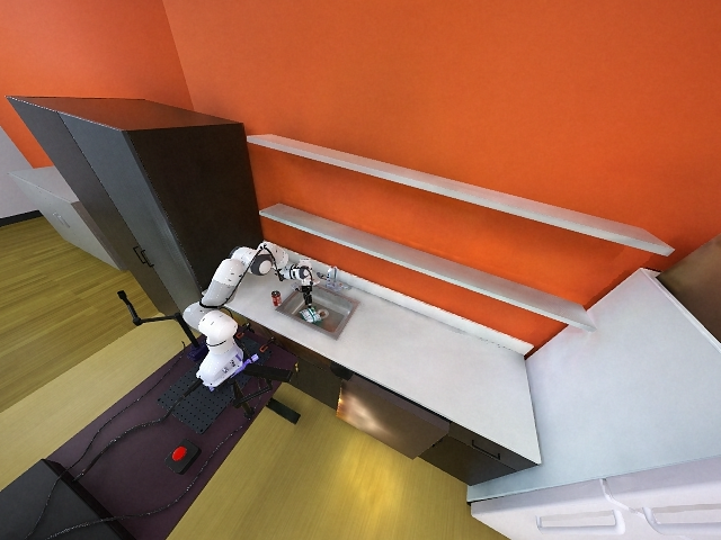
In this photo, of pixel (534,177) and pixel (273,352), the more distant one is pixel (273,352).
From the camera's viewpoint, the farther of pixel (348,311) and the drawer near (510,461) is pixel (348,311).
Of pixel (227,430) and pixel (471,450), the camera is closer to pixel (227,430).
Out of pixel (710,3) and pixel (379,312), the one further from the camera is pixel (379,312).
